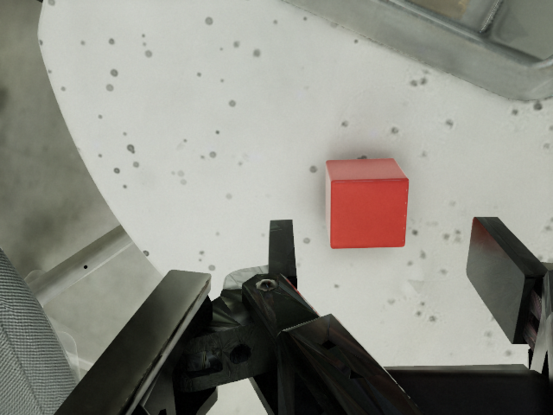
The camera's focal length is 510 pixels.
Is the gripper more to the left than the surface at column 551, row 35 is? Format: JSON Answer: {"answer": true}
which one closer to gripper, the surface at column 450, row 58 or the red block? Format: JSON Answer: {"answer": "red block"}
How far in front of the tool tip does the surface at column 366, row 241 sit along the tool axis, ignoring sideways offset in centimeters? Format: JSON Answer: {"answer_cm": 3.2}
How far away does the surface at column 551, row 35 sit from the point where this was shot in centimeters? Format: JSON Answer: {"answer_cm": 21.4}
